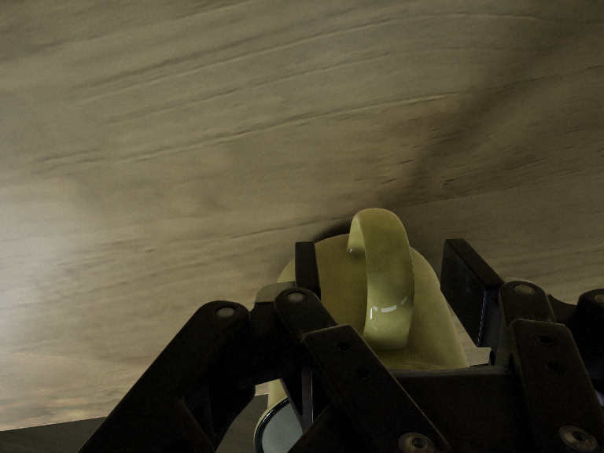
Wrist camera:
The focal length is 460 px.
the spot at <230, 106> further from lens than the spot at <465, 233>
No.
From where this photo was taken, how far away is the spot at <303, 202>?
21.5cm.
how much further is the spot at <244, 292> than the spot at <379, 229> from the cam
9.0cm.
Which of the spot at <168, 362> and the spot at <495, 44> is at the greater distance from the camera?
The spot at <495, 44>.
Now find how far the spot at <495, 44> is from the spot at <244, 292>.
16.7cm.
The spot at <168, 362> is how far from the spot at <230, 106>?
11.6cm.
